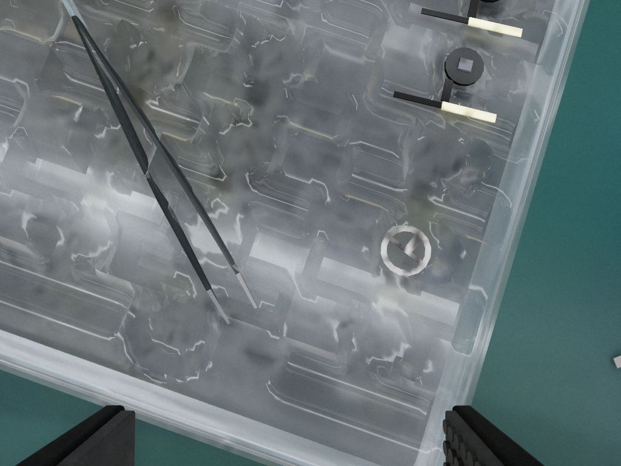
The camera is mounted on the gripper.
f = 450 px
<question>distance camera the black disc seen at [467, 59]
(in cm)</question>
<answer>About 15.8 centimeters</answer>
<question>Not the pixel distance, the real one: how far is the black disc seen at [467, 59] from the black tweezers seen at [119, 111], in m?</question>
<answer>About 0.120 meters</answer>
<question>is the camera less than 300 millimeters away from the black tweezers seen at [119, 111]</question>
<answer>Yes</answer>
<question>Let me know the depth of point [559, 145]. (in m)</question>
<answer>About 0.163 meters</answer>
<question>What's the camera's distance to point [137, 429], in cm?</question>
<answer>About 15.1 centimeters</answer>
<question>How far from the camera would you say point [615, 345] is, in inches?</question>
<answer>About 6.1 inches</answer>
